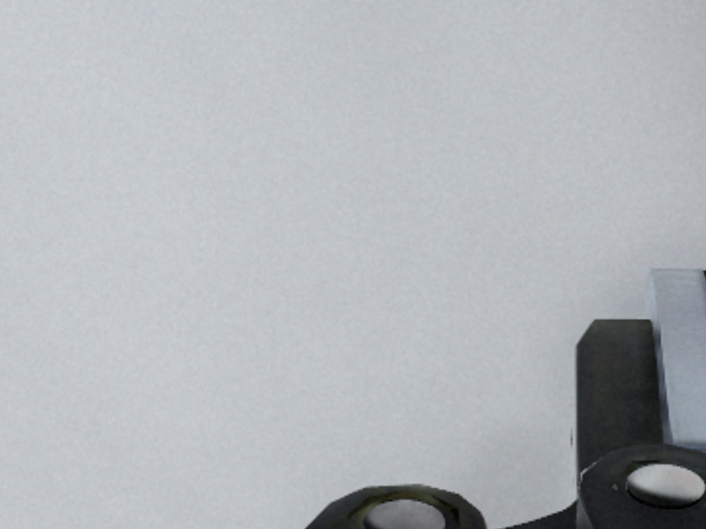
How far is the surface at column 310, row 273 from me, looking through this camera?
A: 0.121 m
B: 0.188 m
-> B: 0.188 m
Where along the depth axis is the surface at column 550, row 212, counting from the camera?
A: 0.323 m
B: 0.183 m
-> B: 0.183 m
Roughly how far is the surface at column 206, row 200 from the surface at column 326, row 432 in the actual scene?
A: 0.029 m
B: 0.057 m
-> A: 0.029 m
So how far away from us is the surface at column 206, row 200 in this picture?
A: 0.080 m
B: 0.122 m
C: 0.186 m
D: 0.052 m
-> C: 0.186 m
